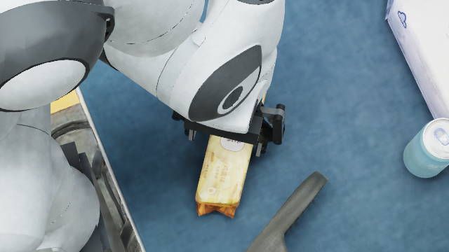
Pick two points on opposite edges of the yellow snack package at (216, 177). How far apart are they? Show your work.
True size ≈ 5.9 cm
Edge pixels: (200, 174), (243, 184)
Apparent size = √((243 − 200)² + (184 − 174)²) = 44 px
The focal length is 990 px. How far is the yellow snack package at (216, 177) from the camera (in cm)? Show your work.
Depth = focal length × true size ÷ apparent size = 990 × 5.9 ÷ 44 = 132.8 cm
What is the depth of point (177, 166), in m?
1.364
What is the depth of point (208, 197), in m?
1.317
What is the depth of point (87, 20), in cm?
69.3
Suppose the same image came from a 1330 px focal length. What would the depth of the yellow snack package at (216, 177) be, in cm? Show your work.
Depth = focal length × true size ÷ apparent size = 1330 × 5.9 ÷ 44 = 178.3 cm
